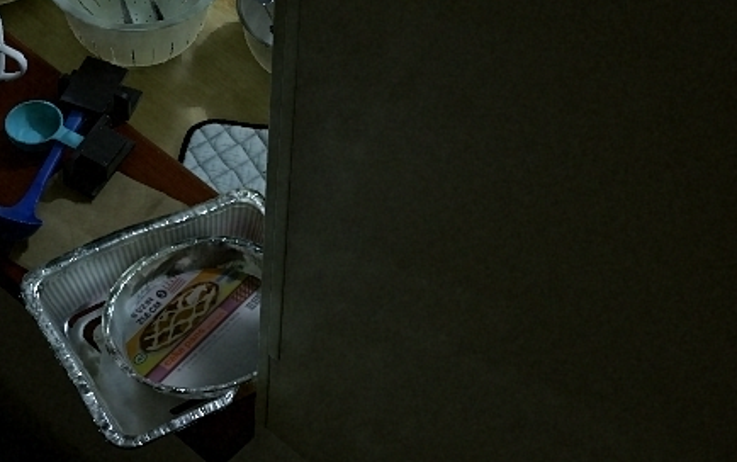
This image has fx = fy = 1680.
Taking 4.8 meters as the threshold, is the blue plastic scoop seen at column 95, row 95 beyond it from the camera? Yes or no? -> No
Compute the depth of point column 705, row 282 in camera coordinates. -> Approx. 1.2 meters
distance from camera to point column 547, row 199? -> Approx. 1.3 meters
